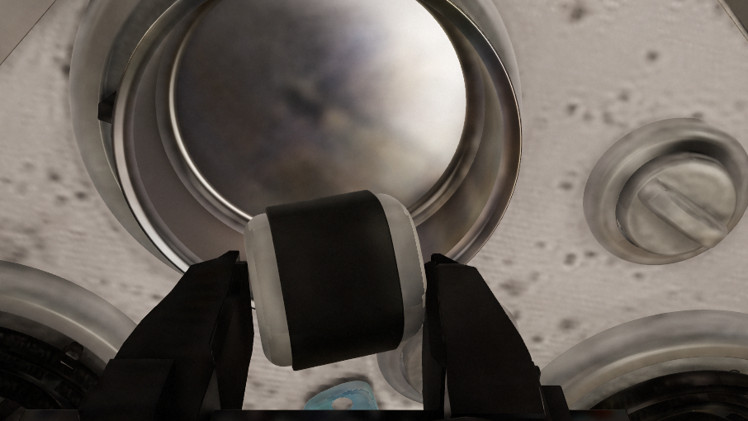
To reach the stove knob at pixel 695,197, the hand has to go right.
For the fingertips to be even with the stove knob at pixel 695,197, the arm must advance 6.8 centimeters.
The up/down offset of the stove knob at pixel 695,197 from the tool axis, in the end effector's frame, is 1.1 centimeters down.
